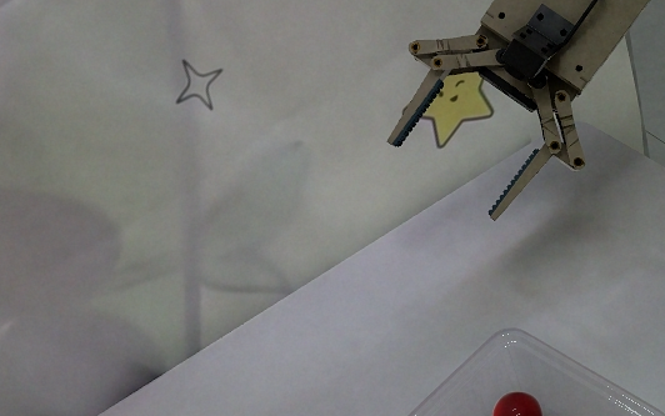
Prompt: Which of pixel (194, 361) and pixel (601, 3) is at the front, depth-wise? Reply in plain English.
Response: That would be pixel (601, 3).

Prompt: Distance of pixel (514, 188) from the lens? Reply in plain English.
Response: About 0.569 meters from the camera.

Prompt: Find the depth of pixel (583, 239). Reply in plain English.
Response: 0.635 meters from the camera.

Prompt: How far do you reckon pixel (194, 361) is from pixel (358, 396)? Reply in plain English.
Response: Around 0.155 meters.

